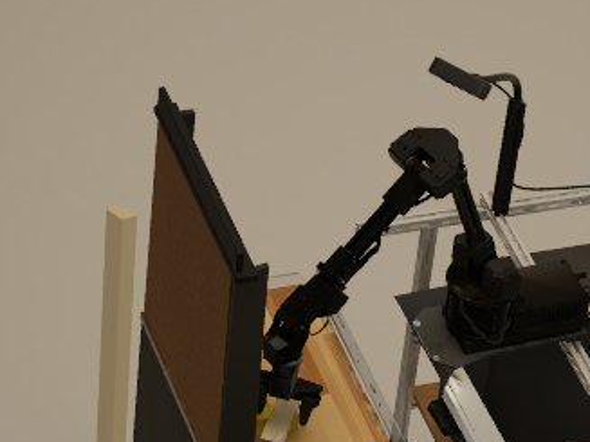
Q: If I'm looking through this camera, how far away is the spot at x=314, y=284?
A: 14.1 ft
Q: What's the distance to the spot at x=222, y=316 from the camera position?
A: 13.9 ft
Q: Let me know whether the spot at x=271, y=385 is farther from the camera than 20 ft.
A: No
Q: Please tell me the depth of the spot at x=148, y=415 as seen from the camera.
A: 15.3 ft
